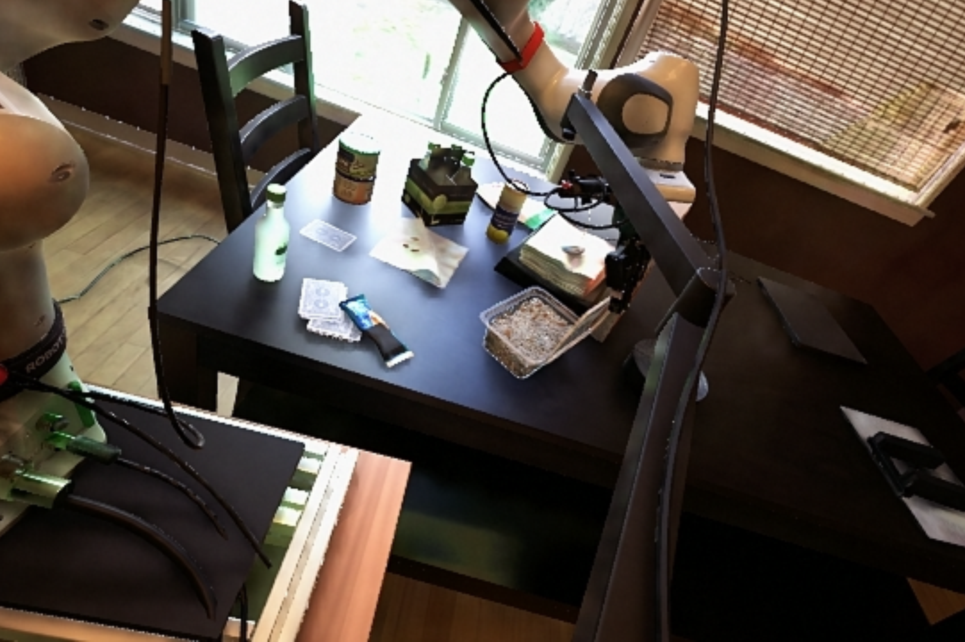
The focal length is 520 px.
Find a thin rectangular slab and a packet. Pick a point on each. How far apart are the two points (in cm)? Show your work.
Thin rectangular slab: pixel (812, 325), depth ≈ 141.1 cm
Packet: pixel (387, 350), depth ≈ 80.7 cm
Difference in the image plane ≈ 100.6 cm
Depth difference = 141.1 - 80.7 = 60.4 cm
Distance = sqrt(difference in the image plane^2 + depth difference^2) = sqrt(100.6^2 + 60.4^2) = 117.3 cm
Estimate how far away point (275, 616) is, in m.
0.49
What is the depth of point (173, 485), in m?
0.51
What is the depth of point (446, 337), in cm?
89.3
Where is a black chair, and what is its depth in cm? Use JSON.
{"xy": [232, 166], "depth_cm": 90.4}
